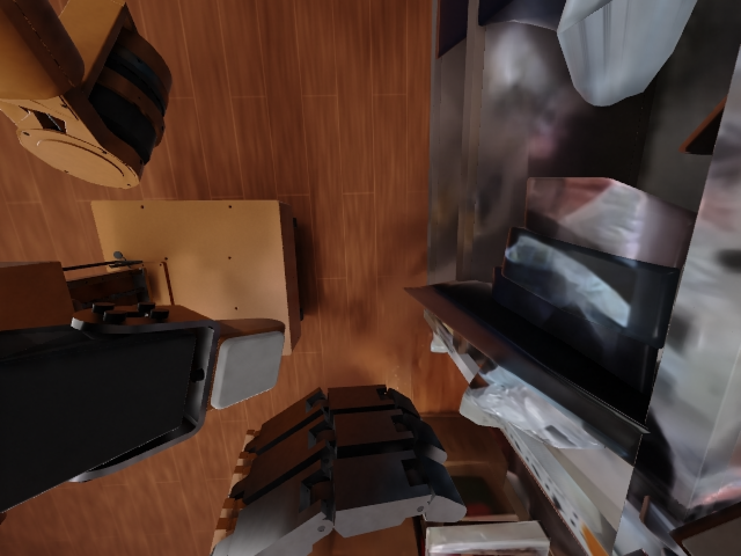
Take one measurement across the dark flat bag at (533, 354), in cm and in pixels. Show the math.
True size ≈ 10.5 cm
Endpoints: (516, 378), (550, 333)
Size in the image = sqrt((550 - 516)^2 + (378 - 333)^2) = 56 px
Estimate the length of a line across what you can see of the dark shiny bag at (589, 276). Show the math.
True size ≈ 10.6 cm
Endpoints: (579, 317), (596, 250)
Size in the image = sqrt((596 - 579)^2 + (317 - 250)^2) = 69 px
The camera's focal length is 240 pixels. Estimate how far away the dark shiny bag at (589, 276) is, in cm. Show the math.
Depth = focal length * true size / size in the image = 240 * 10.6 / 69 = 36.9 cm
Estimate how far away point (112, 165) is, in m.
0.220
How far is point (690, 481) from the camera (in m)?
0.227
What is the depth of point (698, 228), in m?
0.216
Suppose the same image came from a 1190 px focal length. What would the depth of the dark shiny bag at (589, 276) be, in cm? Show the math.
Depth = focal length * true size / size in the image = 1190 * 10.6 / 69 = 182.8 cm
